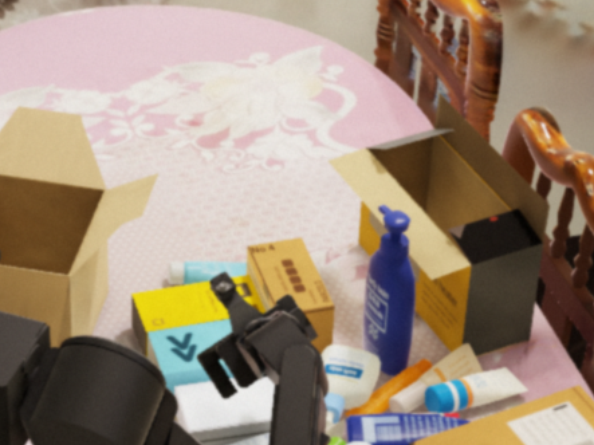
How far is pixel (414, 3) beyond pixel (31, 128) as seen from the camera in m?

~0.53m

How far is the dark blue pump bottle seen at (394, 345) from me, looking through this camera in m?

~2.98m

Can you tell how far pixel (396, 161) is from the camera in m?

~3.19m

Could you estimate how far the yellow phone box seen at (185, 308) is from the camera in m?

~3.03m

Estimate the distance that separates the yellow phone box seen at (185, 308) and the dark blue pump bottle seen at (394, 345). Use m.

~0.30m

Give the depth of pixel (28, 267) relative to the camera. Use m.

~3.14m

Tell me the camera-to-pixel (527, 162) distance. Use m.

~3.24m

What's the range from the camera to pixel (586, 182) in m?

~3.04m

